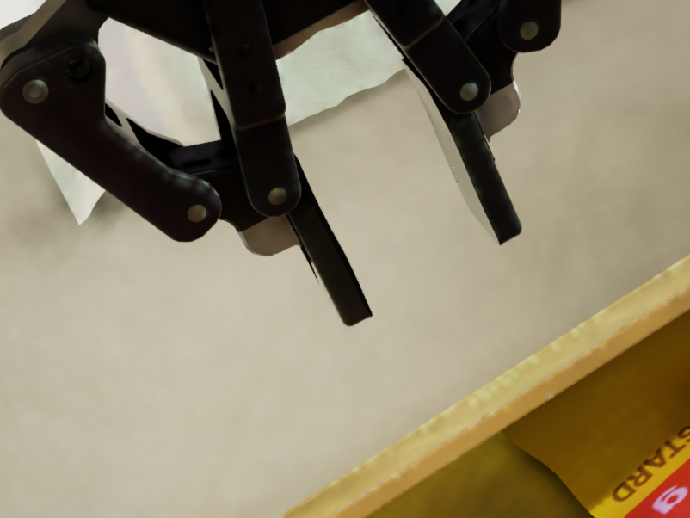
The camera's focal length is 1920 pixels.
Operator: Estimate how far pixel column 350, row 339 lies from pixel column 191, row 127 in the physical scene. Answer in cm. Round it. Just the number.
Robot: 8
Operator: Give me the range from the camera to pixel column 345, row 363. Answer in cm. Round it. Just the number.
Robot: 58
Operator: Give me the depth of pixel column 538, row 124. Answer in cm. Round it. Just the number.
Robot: 58
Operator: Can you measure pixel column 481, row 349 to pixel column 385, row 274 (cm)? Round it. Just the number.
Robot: 4
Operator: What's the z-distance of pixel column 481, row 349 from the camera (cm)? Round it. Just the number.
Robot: 58
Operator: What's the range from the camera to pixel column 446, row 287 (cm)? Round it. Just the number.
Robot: 58
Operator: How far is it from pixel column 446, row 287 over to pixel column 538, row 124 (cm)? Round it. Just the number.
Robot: 6
